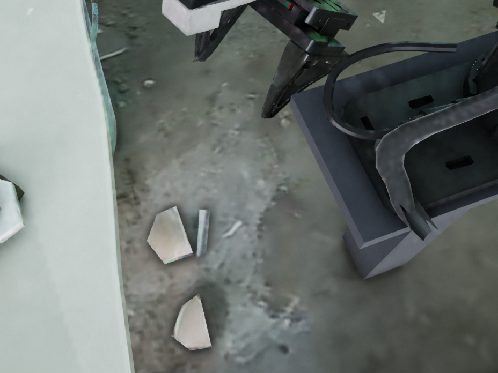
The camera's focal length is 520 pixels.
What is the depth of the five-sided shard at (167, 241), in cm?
59.3
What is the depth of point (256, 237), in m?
0.588
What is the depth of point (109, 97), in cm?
60.7
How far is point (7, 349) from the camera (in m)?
0.185
